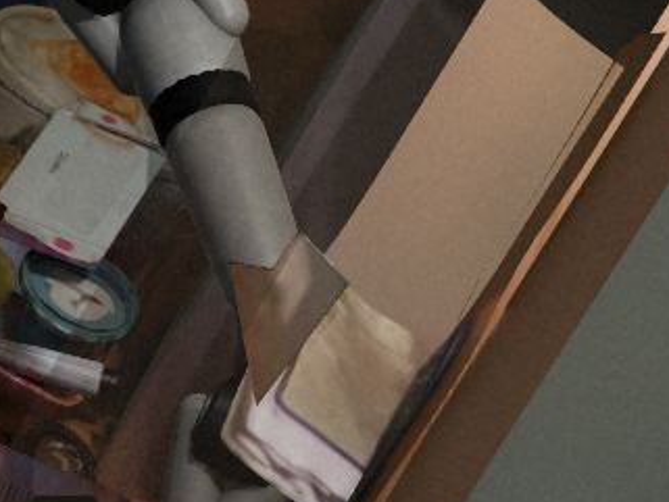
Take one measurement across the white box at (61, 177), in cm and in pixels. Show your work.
True size ≈ 8.3 cm
Opposite edges: (25, 153), (126, 220)
Size in pixels = √((126 - 25)² + (220 - 153)²) = 121 px
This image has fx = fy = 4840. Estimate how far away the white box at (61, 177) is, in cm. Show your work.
Distance = focal length × true size / size in pixels = 4840 × 8.3 / 121 = 332.0 cm
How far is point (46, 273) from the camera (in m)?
3.270
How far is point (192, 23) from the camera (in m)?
2.901
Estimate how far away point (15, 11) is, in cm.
343.8
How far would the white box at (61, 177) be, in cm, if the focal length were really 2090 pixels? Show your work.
Distance = focal length × true size / size in pixels = 2090 × 8.3 / 121 = 143.4 cm
